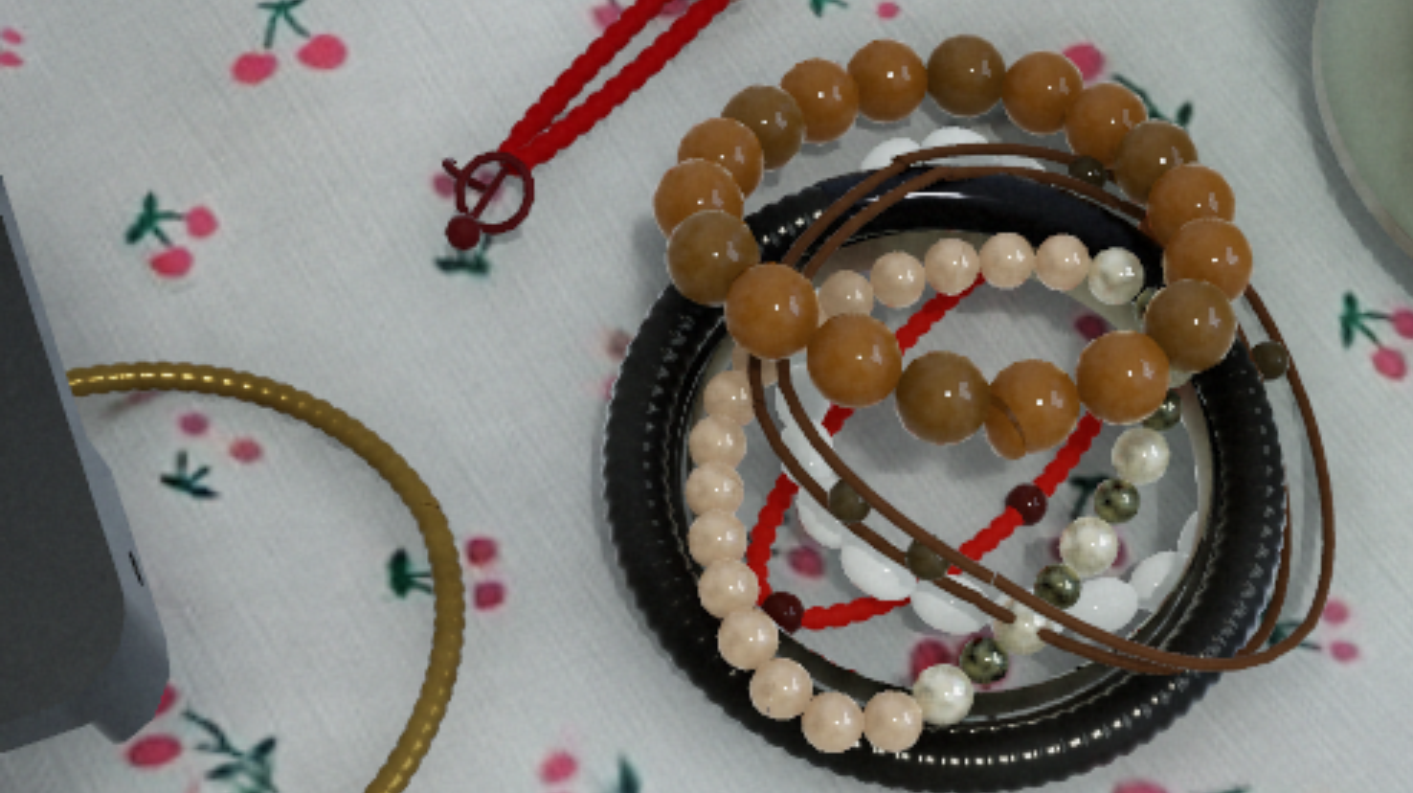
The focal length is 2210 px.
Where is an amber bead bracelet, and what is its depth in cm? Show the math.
Position in the image: (1204, 245)
Opposite edges: (721, 115), (1217, 364)
Apparent size = √((1217 - 721)² + (364 - 115)²) = 555 px
Actual size ≈ 6.7 cm
Distance = focal length · actual size / apparent size = 2210 · 6.7 / 555 = 26.7 cm
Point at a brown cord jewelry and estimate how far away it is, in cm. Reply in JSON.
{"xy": [848, 492], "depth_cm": 24.2}
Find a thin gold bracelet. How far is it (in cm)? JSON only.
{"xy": [124, 380], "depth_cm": 25.5}
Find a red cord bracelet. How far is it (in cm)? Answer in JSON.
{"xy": [538, 127], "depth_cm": 27.5}
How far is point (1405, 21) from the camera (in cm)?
26.4
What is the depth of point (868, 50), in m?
0.28
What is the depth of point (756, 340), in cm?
24.4
